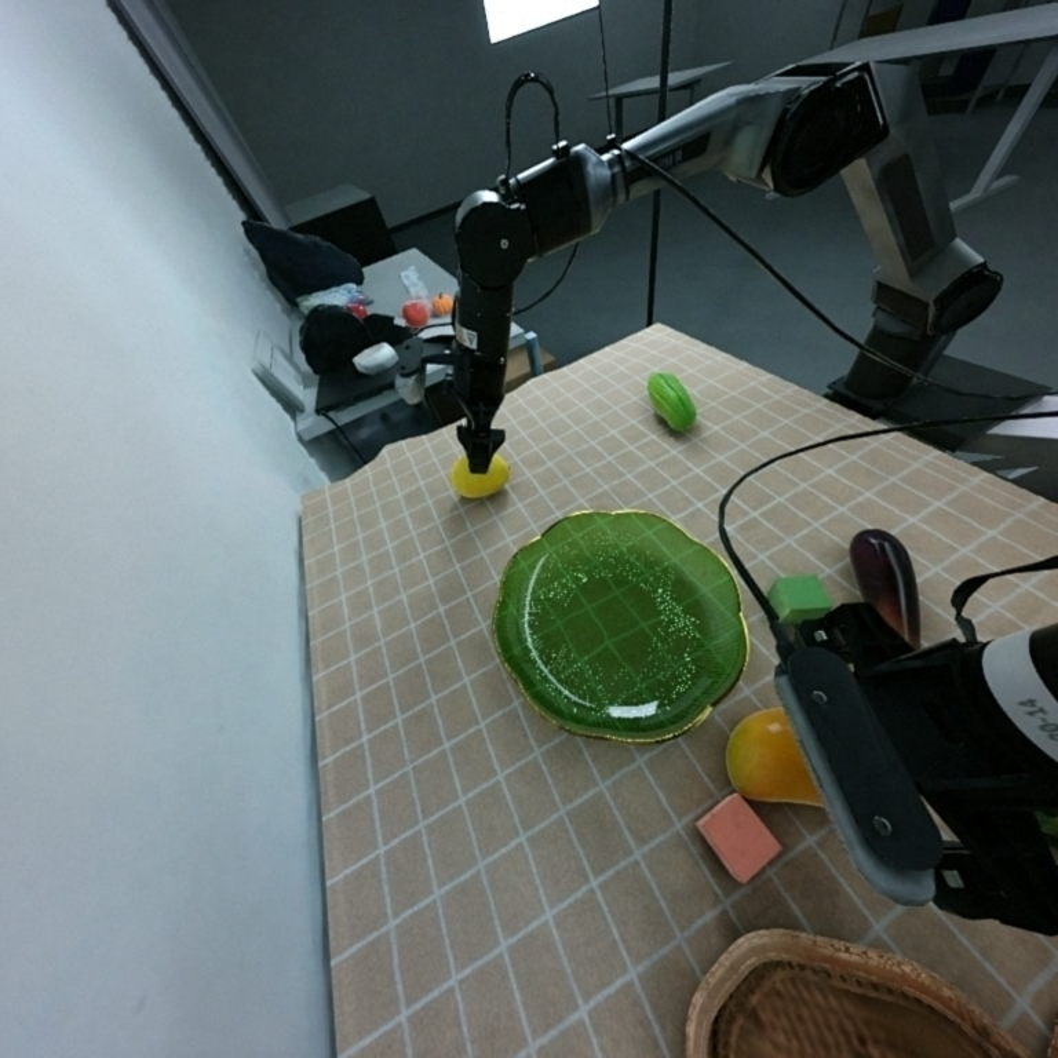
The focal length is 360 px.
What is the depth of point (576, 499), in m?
0.50
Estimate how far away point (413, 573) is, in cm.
48.5
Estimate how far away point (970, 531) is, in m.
0.37
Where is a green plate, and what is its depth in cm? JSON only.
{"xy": [605, 666], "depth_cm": 35.9}
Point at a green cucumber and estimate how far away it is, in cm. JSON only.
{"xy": [678, 412], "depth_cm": 51.7}
